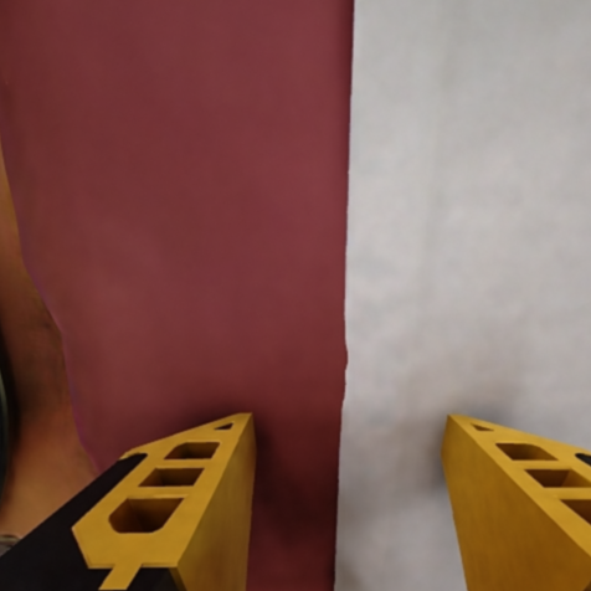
The estimated distance from the surface at column 502, row 124 to the surface at column 538, row 545 is 3.4 inches.
For the surface at column 502, row 124 versus the surface at column 448, row 535, closer to the camera is the surface at column 502, row 124.
From the camera's viewpoint, the farther of the surface at column 18, row 291 and the surface at column 561, row 292 is the surface at column 18, row 291.
The estimated depth of the surface at column 417, row 15 from the camera is 3.0 inches.
As the crow flies, the surface at column 577, row 339 to the surface at column 561, row 292 is 0.7 inches.
